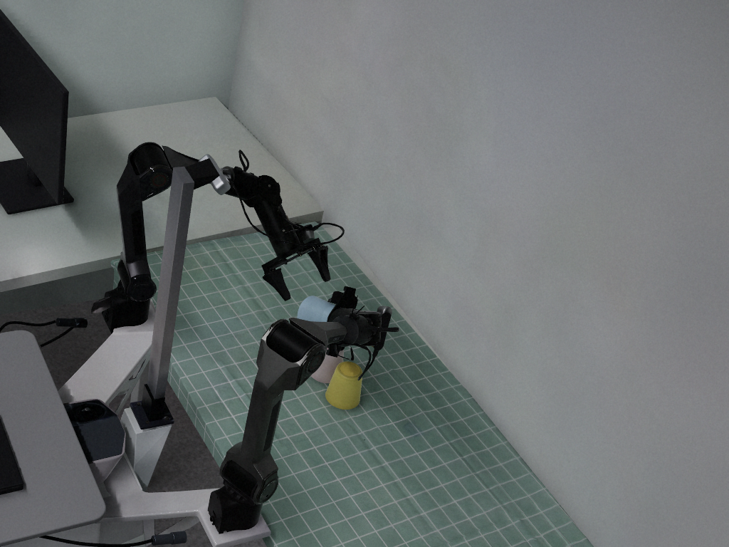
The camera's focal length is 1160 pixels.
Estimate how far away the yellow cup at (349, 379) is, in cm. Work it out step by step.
Real size ~ 10.2 cm
Edges: (338, 408), (356, 364)
Apparent size = sqrt((356 - 338)**2 + (408 - 364)**2) = 48 px
Distance = focal length * real size / apparent size = 1160 * 10.2 / 48 = 246.5 cm
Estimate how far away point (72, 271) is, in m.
2.698
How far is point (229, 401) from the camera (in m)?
2.436
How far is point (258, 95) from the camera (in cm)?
330.4
